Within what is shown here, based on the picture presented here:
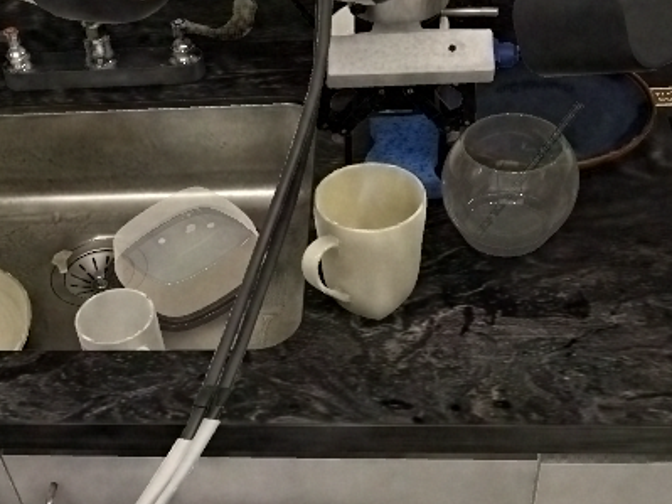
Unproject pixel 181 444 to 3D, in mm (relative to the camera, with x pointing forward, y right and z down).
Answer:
(337, -52, 64)

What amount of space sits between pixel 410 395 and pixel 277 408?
109 mm

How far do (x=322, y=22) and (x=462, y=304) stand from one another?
1.781 ft

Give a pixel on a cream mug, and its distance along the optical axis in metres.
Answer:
[373, 255], 0.847 metres

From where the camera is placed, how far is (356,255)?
0.850 metres

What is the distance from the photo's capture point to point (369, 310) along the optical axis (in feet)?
2.953

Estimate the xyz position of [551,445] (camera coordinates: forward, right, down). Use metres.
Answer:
(0.832, 0.171, 0.155)

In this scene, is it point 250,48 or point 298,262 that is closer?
point 298,262

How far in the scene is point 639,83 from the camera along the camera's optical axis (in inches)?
43.93

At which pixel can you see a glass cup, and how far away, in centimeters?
(507, 194), 89.9 centimeters

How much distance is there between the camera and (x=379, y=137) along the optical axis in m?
1.077

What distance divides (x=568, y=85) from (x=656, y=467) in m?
0.458

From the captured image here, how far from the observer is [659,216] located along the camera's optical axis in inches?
39.30

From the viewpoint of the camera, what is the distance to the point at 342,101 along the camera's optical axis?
1.170m

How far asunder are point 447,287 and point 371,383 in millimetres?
133

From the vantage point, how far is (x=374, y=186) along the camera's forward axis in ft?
2.992

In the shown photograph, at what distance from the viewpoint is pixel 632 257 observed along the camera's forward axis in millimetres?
958
